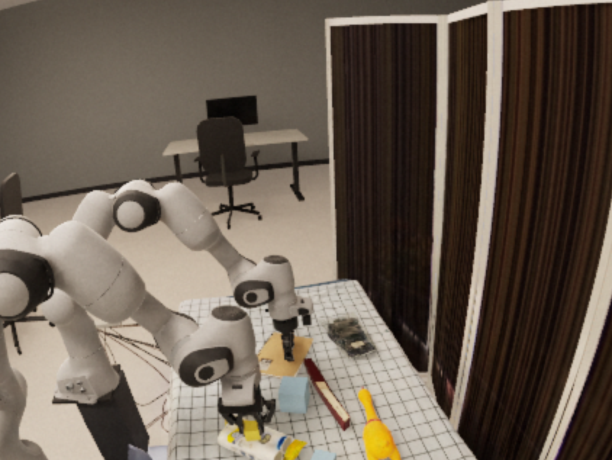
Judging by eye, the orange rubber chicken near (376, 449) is 91 centimetres from the camera.
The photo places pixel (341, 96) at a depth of 169 centimetres.
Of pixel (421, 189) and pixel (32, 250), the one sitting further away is pixel (421, 189).
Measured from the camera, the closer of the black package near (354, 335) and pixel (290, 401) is pixel (290, 401).
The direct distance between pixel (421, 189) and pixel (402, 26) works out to 63 centimetres.
